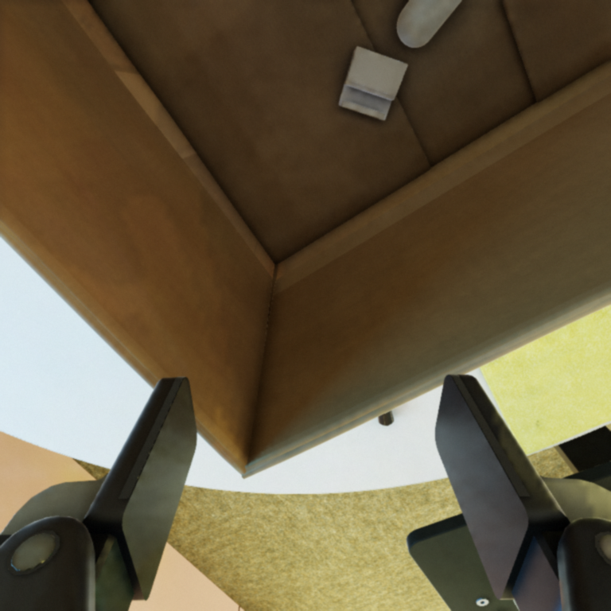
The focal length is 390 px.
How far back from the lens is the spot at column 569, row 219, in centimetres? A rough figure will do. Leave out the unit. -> 17
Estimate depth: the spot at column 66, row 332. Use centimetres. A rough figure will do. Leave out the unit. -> 45
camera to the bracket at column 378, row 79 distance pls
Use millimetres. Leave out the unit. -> 316
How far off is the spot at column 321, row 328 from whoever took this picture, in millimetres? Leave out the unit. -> 225
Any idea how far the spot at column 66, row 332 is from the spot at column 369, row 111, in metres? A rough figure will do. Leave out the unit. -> 0.40
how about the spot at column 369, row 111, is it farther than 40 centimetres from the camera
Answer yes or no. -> no
